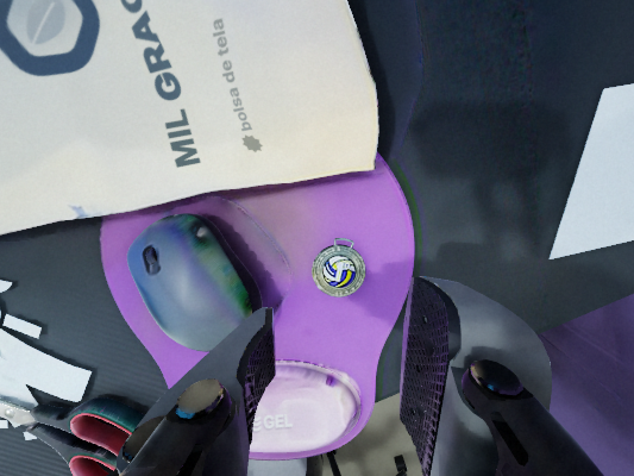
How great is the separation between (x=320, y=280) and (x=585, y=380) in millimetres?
997

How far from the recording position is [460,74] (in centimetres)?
13.3

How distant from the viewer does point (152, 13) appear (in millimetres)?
115

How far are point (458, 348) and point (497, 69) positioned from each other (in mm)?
175

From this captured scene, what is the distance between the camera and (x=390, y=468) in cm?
106.6

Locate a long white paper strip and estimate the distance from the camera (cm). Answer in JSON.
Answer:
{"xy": [23, 364], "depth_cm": 17.7}

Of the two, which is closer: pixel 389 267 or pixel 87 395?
pixel 389 267

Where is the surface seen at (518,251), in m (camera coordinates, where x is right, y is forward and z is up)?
(0.139, 0.143, -0.009)

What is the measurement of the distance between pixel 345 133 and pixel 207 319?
12.6 cm

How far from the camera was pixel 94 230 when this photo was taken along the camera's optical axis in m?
0.165

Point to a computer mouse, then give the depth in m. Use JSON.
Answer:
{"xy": [212, 276], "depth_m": 0.131}

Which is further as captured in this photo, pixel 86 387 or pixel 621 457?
pixel 621 457

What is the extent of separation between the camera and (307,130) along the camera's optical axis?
12.1 cm

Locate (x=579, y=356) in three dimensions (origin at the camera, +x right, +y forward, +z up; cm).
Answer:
(76.2, 58.6, -34.1)

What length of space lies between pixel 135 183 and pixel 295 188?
0.298 feet

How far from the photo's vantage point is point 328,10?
0.103 meters

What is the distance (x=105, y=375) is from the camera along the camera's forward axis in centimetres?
17.7

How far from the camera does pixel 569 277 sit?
0.142 m

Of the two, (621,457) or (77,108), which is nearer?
(77,108)

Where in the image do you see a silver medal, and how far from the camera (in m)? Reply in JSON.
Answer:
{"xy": [333, 269], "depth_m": 0.150}
